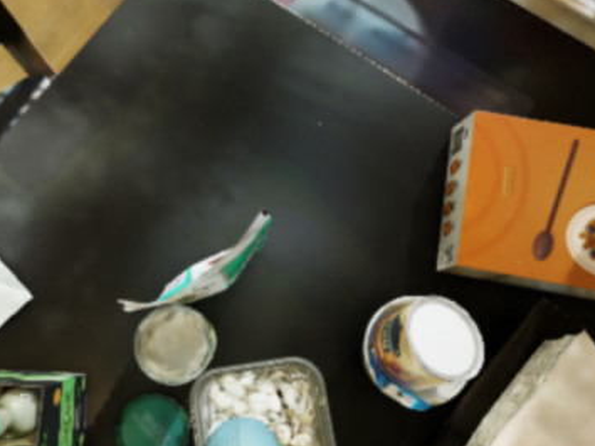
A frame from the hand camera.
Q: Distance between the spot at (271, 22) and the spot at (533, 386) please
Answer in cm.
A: 55 centimeters
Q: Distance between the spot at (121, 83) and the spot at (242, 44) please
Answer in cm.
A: 18 centimeters
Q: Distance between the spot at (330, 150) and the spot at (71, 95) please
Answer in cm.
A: 36 centimeters
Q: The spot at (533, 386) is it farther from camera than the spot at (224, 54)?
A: No
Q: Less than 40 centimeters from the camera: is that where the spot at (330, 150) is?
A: No
